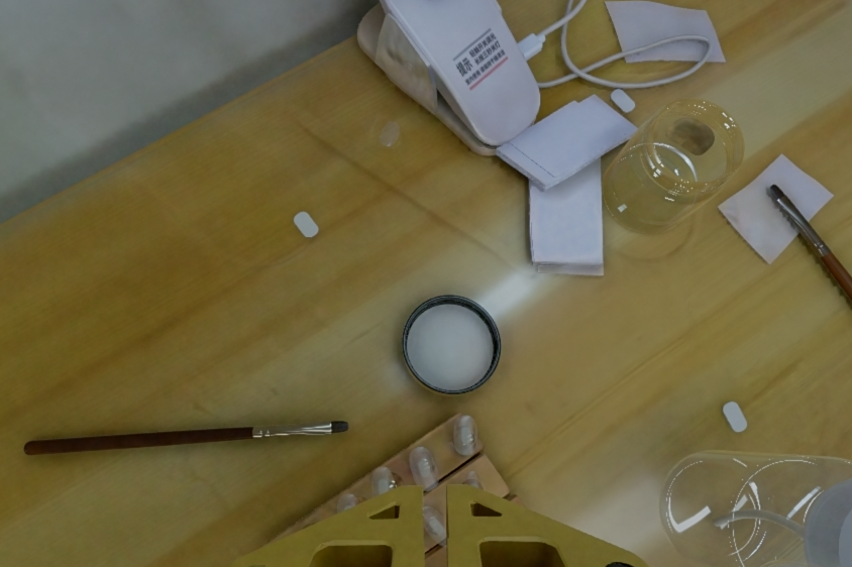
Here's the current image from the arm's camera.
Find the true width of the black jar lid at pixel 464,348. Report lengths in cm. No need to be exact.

around 5 cm

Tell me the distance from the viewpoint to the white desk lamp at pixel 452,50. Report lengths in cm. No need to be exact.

around 26 cm

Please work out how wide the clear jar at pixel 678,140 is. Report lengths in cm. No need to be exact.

around 5 cm

